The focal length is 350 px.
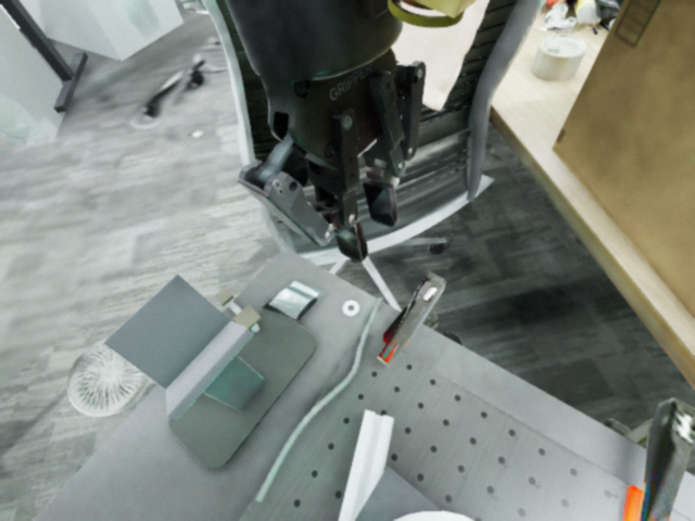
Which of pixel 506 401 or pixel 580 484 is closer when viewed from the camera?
pixel 580 484

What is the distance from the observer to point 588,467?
0.287 meters

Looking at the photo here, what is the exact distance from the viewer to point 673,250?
0.409m

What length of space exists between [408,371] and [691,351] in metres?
0.321

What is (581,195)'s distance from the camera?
0.517m

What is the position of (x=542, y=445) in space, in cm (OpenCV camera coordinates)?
(16.7, 15.8, 29.8)

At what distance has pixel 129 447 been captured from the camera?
341mm

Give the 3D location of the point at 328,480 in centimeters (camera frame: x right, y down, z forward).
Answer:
(-1.6, 18.8, 29.8)

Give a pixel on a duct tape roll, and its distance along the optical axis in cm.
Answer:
(559, 50), 70.1 cm

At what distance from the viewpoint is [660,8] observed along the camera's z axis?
1.199 feet

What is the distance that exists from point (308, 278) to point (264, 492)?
8.87 inches

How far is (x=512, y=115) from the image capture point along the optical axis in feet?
2.076

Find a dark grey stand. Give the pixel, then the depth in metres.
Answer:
(215, 358), 0.213 metres

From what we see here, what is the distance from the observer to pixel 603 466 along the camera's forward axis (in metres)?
0.298

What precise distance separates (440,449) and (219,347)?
0.210 metres

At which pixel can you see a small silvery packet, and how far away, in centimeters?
(286,305), 40.3 centimeters

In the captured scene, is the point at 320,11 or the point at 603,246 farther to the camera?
the point at 603,246

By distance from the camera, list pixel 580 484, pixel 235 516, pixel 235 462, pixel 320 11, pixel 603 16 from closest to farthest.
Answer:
pixel 320 11
pixel 580 484
pixel 235 516
pixel 235 462
pixel 603 16

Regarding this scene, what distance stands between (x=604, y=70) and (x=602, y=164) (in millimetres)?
119

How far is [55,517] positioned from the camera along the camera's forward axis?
31.6 cm
